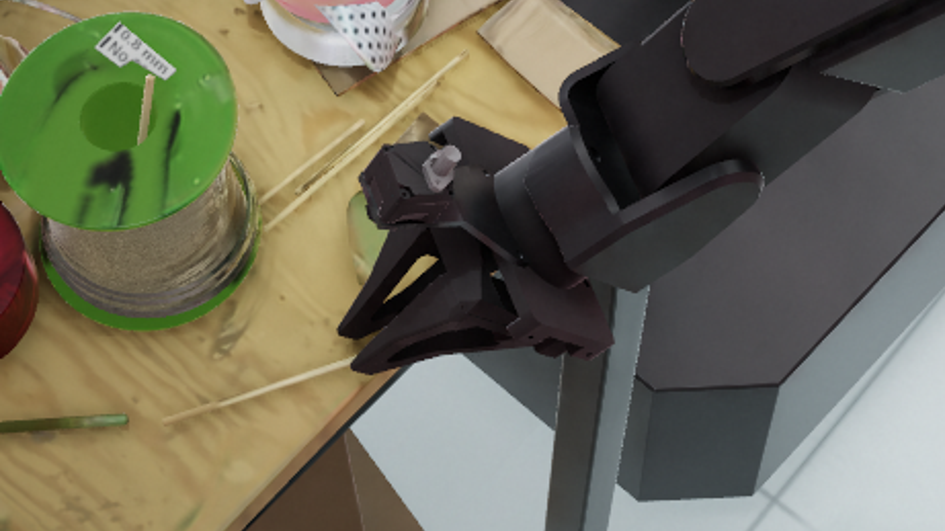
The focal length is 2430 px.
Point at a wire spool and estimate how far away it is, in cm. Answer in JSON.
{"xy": [189, 249], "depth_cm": 103.1}
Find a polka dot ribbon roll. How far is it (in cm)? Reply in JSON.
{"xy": [347, 27], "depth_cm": 108.8}
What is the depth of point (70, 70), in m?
1.004
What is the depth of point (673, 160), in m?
0.952
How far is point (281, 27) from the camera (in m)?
1.112
